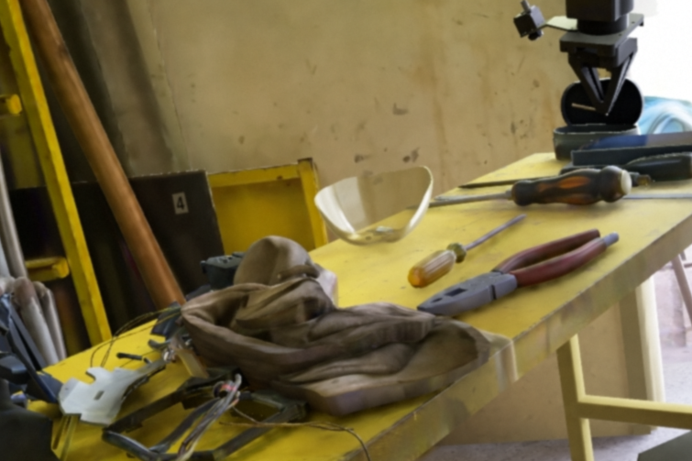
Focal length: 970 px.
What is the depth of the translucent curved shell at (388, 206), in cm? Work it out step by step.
Actual size: about 9.8 cm
Endpoints: (321, 217), (429, 200)
Apparent size = sqrt((429 - 321)^2 + (217 - 200)^2) = 109 px
Depth = focal length * actual size / apparent size = 970 * 9.8 / 109 = 87.2 cm
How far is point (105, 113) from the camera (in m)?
1.485
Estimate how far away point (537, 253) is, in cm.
73.8
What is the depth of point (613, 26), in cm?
106.0
